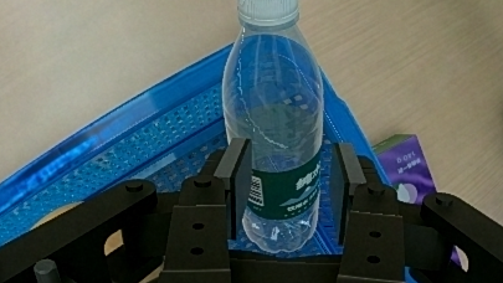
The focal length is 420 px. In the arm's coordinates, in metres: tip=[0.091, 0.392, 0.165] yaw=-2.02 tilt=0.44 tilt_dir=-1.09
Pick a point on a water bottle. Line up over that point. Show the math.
Water bottle: at (261, 78)
Where the gripper would land: (245, 154)
Gap right in the image ≈ 0.000 m
Gap up in the image ≈ 0.042 m
Image right, in the arm's axes = (cos(yaw), sin(yaw)) = (cos(-2.02), sin(-2.02)) = (-0.434, -0.901)
Image up, in the arm's axes = (-sin(yaw), cos(yaw)) = (0.901, -0.434)
Move = gap right · image right + gap up · image up = 0.000 · (-0.434, -0.901) + 0.042 · (0.901, -0.434) = (0.038, -0.018) m
New position = tip + move = (0.091, 0.392) + (0.038, -0.018) = (0.129, 0.374) m
Distance to move = √(0.038² + (-0.018)²) = 0.042 m
Lined up to begin with (within 0.02 m)? 0.042 ≥ 0.02, so no
